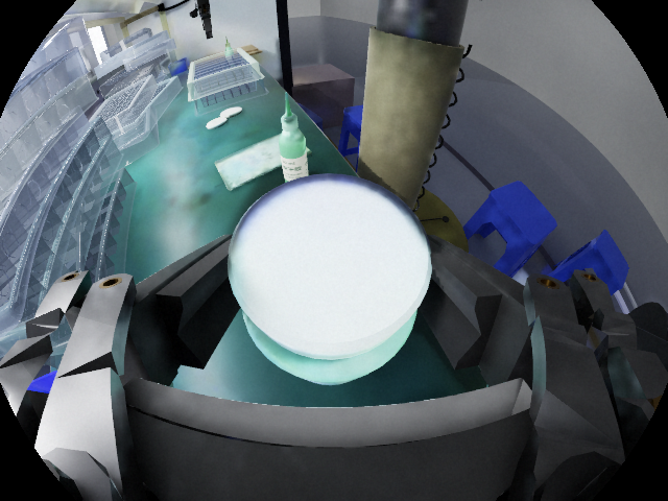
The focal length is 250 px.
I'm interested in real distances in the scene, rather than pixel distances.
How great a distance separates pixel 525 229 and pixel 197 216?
3.152 ft

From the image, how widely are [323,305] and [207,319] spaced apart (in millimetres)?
34

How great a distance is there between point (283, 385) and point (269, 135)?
42.8cm

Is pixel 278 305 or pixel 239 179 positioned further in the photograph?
pixel 239 179

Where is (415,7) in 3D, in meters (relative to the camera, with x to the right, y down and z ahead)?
(0.108, -0.319, 0.200)

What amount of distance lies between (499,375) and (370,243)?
52 millimetres

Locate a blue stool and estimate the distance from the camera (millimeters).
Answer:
[535, 224], 710 millimeters

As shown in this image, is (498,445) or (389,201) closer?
(498,445)

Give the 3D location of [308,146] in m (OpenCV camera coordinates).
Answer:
(-0.046, -0.185, 0.413)

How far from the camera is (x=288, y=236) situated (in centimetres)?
7.7

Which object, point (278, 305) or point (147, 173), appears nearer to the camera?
point (278, 305)

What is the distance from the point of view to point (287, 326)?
62 millimetres

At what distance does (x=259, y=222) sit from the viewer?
0.079 metres

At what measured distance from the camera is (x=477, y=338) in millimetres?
50

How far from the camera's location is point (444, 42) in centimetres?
23.6

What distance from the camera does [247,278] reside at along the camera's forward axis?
69mm

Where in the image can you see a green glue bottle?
(287, 146)

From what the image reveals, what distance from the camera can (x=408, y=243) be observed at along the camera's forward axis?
0.076 meters

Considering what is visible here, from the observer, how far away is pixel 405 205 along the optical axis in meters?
0.085
